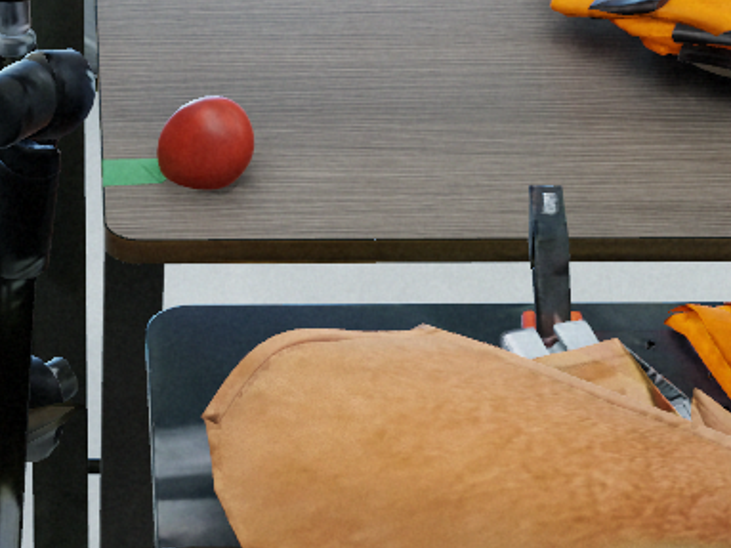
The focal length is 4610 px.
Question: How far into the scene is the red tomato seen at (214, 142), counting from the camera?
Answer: 2.21 meters

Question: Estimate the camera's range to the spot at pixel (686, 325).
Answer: 2.02 meters

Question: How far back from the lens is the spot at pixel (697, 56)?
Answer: 2.30 meters

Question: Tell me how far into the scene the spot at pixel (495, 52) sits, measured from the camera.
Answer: 2.35 meters

